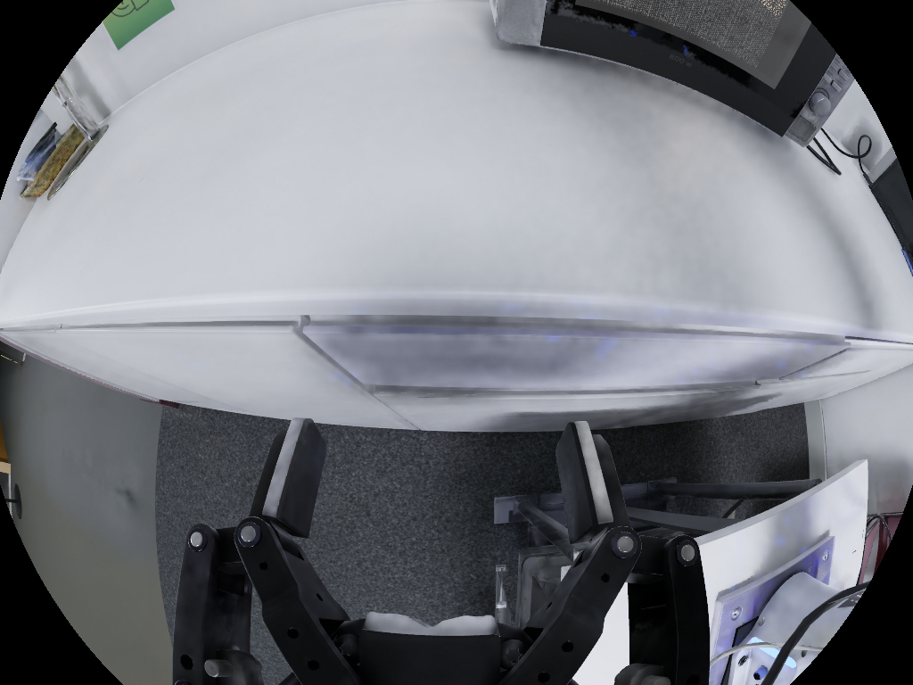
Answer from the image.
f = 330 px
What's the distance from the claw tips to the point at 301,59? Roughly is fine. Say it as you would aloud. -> Forty-one centimetres.
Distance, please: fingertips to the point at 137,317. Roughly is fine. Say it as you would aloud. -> Twenty-three centimetres.
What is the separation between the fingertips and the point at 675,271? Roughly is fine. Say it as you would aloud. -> Thirteen centimetres.
